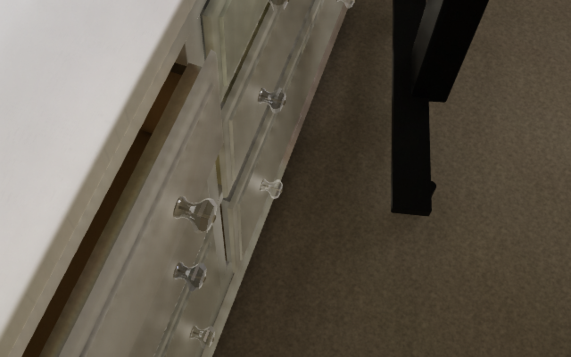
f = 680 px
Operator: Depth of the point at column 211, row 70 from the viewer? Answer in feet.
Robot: 1.9
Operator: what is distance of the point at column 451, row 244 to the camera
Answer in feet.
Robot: 4.4
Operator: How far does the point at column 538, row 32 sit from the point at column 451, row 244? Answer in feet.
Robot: 2.0
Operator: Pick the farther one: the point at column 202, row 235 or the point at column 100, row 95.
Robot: point at column 202, row 235
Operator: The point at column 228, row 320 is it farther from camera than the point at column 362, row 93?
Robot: No
